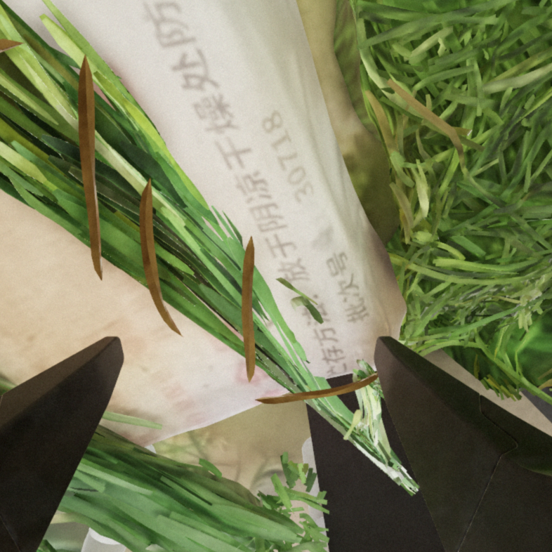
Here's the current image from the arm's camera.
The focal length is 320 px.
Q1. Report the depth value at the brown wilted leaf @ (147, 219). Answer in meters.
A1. About 0.118 meters from the camera.

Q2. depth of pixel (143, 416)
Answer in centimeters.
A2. Around 20.0 centimeters.

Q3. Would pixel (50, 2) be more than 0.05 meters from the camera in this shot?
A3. Yes

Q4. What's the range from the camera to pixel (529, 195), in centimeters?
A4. Close to 24.9 centimeters.

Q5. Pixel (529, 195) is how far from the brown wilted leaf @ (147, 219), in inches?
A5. About 11.0 inches apart.

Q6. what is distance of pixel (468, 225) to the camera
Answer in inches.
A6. I'd estimate 10.3 inches.

